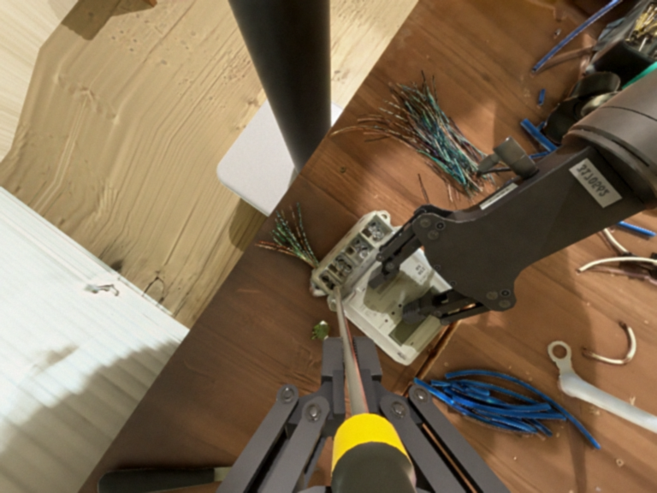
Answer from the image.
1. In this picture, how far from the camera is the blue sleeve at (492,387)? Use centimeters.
23.9 centimeters.
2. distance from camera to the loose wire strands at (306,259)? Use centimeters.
23.4 centimeters.
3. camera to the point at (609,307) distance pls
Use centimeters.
24.1 centimeters.
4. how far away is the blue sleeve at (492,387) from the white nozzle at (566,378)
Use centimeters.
7.6 centimeters.
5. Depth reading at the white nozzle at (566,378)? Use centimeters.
23.3 centimeters.
